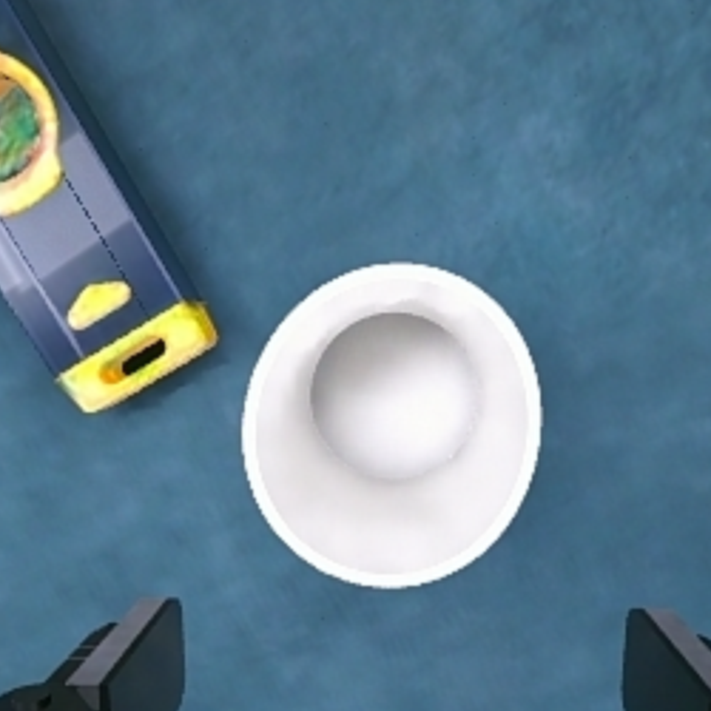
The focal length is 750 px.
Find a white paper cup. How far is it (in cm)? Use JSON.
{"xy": [413, 484], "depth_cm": 23.9}
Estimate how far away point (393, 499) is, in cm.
22.8
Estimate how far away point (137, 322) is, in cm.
22.4
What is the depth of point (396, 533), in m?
0.202
